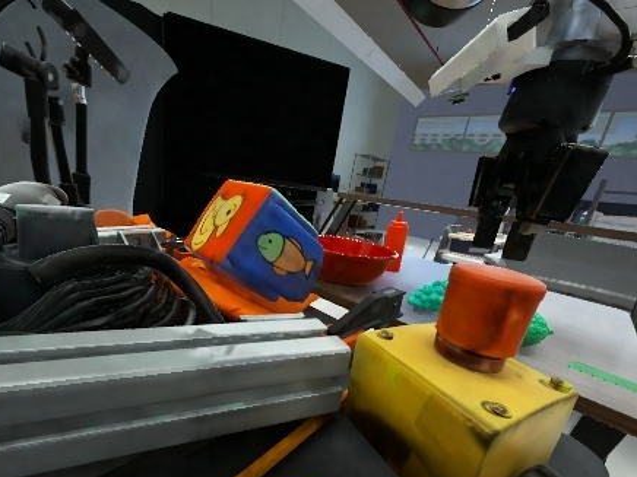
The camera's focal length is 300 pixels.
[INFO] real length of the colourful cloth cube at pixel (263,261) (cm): 12.1
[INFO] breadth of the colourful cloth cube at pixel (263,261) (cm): 8.0
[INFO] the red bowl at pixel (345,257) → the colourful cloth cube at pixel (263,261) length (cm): 19.0
